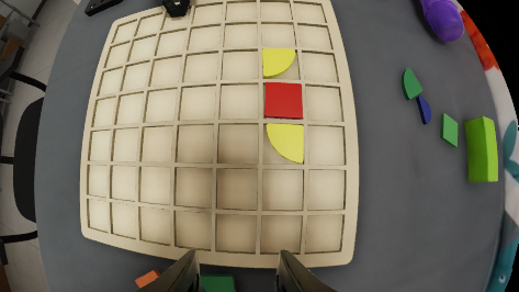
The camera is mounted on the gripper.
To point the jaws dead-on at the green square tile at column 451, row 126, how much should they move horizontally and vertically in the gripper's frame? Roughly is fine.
right 20 cm and up 7 cm

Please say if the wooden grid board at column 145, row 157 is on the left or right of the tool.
left

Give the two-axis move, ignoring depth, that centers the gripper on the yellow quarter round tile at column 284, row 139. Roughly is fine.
right 3 cm and up 5 cm

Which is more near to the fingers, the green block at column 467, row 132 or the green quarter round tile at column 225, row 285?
the green quarter round tile

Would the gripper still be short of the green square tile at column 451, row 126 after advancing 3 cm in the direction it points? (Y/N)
Y

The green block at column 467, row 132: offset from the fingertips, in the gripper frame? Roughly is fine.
right 23 cm, up 7 cm and forward 4 cm

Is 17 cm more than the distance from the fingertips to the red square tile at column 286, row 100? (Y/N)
Y

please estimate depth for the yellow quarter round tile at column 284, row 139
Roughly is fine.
13 cm

